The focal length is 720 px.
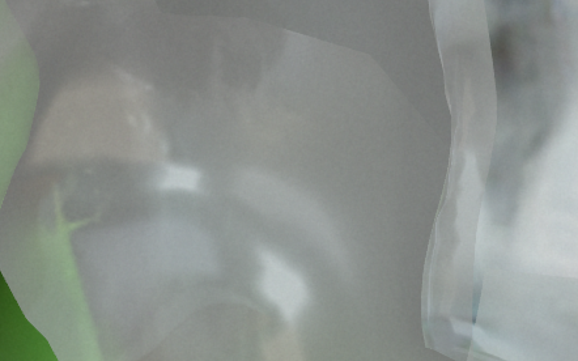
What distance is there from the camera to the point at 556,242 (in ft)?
0.623

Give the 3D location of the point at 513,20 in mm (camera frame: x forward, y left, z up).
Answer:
(197, -60, 43)

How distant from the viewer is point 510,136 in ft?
0.622

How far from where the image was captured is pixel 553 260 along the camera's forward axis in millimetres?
190

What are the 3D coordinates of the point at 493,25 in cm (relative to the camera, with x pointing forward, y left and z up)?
(19.6, -5.5, 4.1)

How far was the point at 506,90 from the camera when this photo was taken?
191mm

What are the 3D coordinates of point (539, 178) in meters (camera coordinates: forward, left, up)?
(0.190, -0.066, 0.000)

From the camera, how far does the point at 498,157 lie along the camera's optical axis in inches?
7.44

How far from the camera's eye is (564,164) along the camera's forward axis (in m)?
0.192

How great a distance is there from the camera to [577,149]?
0.192m

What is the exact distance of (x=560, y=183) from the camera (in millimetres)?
191

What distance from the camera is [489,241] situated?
189 mm
